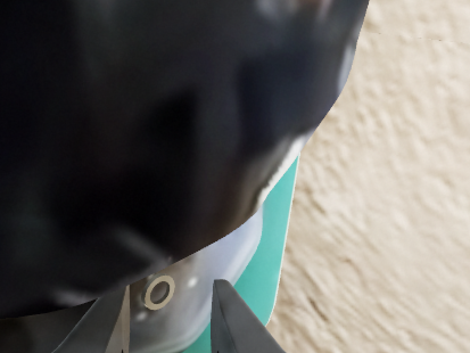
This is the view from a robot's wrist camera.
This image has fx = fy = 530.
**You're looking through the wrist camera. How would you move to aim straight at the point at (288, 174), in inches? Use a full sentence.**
To point right at the point at (288, 174), I need to shift 1.3 in to the right and 0.2 in up.

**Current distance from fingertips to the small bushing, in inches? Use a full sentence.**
The gap between the jaw tips and the small bushing is about 0.4 in.

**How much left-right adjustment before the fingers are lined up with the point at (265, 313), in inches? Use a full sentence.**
The TCP must translate sideways to align with the point at (265, 313), by 1.2 in to the right.

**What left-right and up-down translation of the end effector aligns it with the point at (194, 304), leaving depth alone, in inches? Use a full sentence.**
In its own frame, the gripper should go toward the point at (194, 304) by 0.2 in to the right and 0.6 in down.

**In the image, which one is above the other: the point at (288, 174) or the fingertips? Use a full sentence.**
In the image, the point at (288, 174) is above the fingertips.

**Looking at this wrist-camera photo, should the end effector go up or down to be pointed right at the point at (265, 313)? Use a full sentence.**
In this camera frame, the fingers aim at the point at (265, 313) once they move down.

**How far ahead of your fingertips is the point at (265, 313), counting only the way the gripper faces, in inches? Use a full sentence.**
Moving straight along its axis, the tool tip reaches the level of the point at (265, 313) after 1.5 in.

